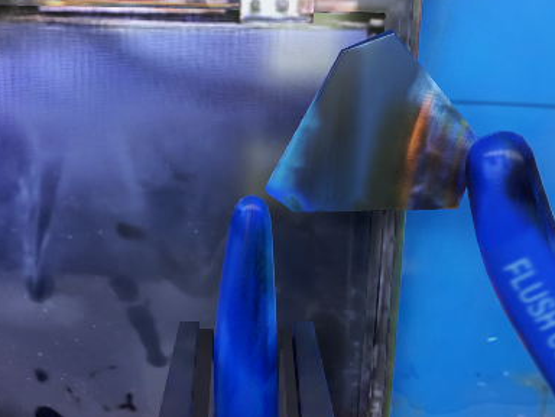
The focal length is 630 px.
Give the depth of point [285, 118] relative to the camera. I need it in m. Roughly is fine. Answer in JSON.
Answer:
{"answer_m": 0.15}
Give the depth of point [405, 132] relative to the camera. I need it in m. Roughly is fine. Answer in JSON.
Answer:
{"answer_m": 0.11}
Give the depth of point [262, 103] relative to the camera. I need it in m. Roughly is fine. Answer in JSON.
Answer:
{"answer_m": 0.15}
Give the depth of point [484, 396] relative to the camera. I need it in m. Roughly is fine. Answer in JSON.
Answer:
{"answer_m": 0.18}
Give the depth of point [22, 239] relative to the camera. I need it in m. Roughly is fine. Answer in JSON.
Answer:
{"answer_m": 0.17}
